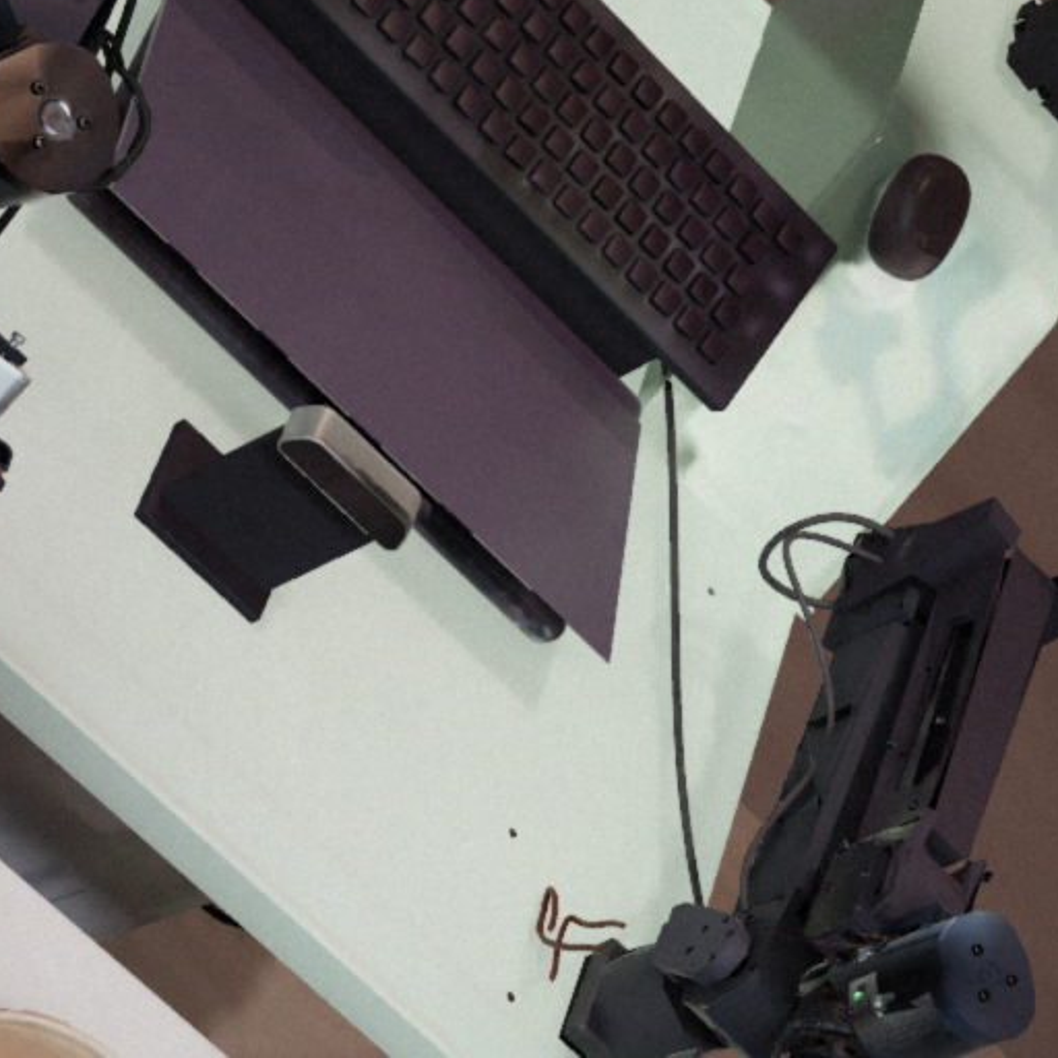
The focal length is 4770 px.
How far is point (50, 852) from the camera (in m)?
2.451
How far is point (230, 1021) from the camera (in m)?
3.212
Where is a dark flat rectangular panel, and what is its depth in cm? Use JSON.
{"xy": [391, 313], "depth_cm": 236.3}
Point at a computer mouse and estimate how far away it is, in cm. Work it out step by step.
Position in the image: (906, 224)
Opposite edges: (890, 274), (947, 159)
Size in pixels = sqrt((947 - 890)**2 + (274 - 159)**2) = 128 px
True size ~ 6.9 cm
Depth = focal length * true size / size in pixels = 4770 * 6.9 / 128 = 257.1 cm
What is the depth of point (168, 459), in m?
2.259
